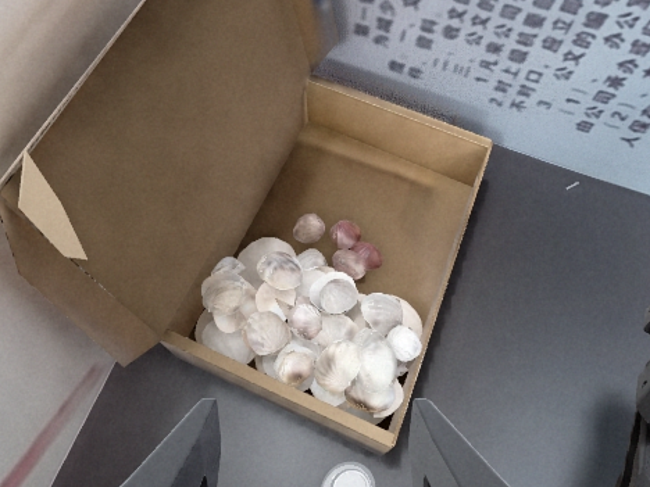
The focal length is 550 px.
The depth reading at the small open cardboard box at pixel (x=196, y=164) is 25 cm.
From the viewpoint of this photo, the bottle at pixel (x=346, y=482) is 24 cm away.
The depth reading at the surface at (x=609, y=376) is 30 cm.
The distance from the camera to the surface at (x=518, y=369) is 30 cm.
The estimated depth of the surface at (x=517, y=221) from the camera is 34 cm.
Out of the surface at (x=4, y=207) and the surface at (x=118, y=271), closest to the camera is the surface at (x=4, y=207).
